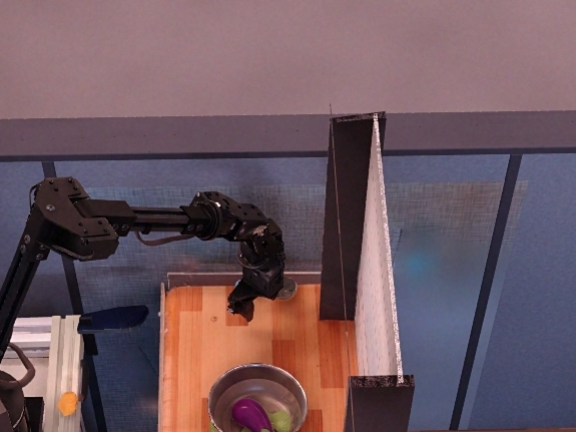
The range from the camera to the purple brinjal at [260, 426] is 1.59 metres.
Taking depth into account, the spot at pixel [181, 82] and the purple brinjal at [260, 426] are 1.25 metres apart.
The estimated distance from the spot at pixel [333, 40] to the stainless steel pan at [280, 393] is 1.30 metres.
Along the camera's viewing axis, the spot at pixel [418, 95] is 2.69 metres out.
